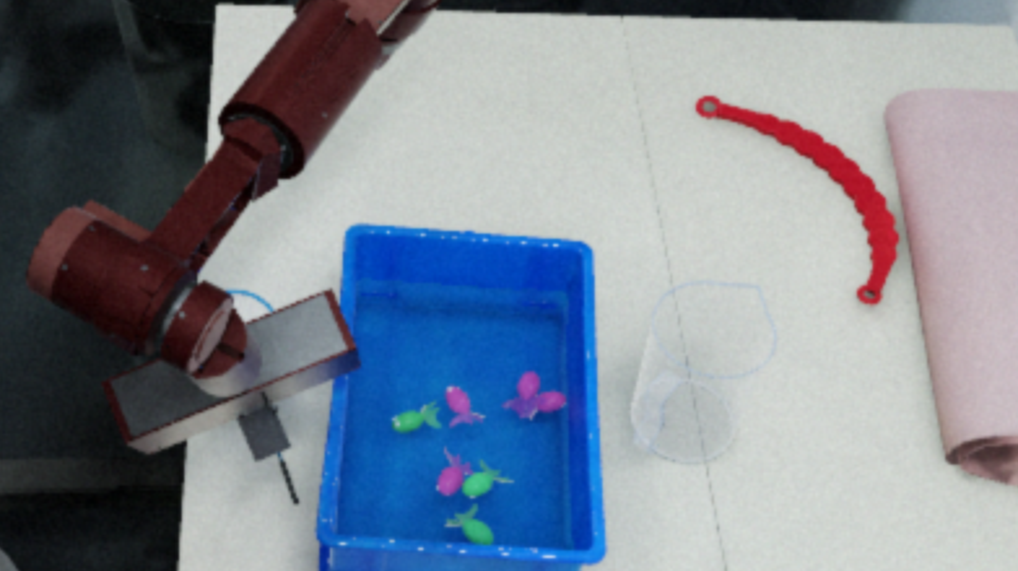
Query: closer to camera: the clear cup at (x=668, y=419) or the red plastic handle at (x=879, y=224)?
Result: the clear cup
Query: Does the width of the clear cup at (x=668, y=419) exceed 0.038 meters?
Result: yes
